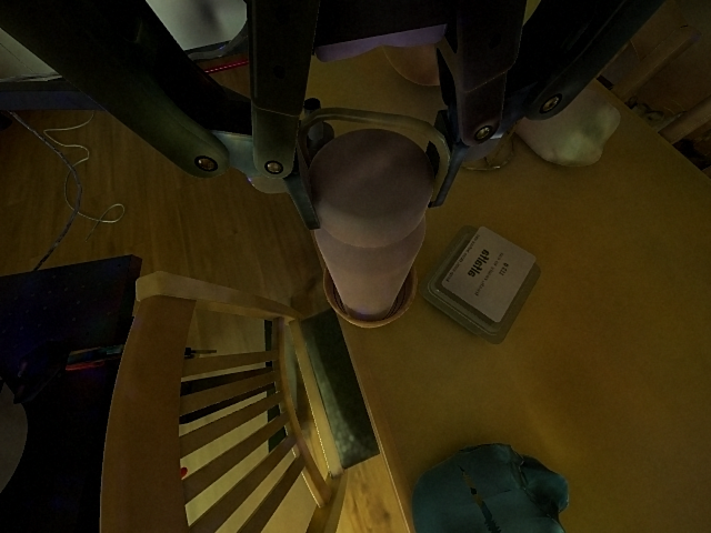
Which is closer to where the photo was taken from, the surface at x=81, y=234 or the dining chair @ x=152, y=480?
the dining chair @ x=152, y=480

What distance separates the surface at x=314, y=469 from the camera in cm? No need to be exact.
approx. 49cm

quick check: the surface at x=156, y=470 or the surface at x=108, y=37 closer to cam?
the surface at x=108, y=37

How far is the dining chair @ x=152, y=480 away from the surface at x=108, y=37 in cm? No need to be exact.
approx. 36cm

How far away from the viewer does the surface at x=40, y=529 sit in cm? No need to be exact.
approx. 25cm

